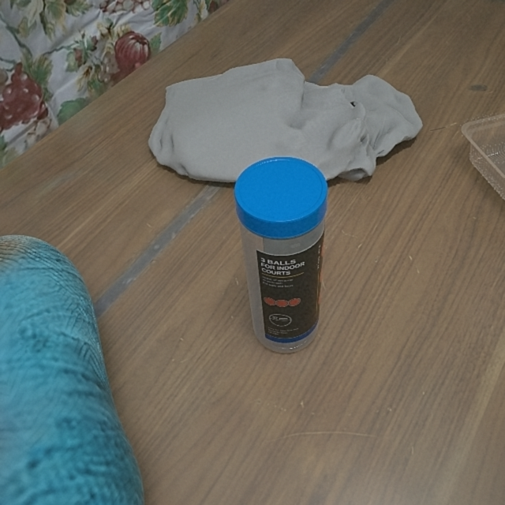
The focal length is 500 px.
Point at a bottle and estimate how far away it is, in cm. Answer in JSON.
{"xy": [282, 267], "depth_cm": 35.6}
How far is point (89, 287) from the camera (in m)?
0.53
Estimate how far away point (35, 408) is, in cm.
34.0
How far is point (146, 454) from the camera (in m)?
0.41
